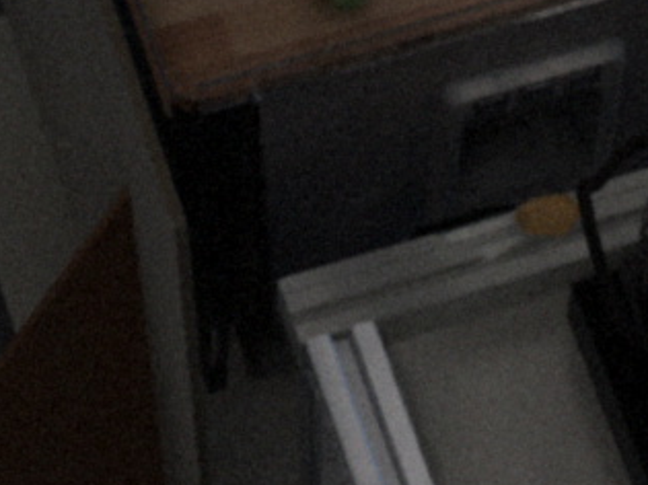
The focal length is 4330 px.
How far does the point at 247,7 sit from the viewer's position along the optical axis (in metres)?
2.365

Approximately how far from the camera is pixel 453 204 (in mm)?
2609

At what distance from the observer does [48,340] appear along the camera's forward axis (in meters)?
2.466

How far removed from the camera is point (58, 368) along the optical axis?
2509mm

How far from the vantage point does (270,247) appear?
261.0cm
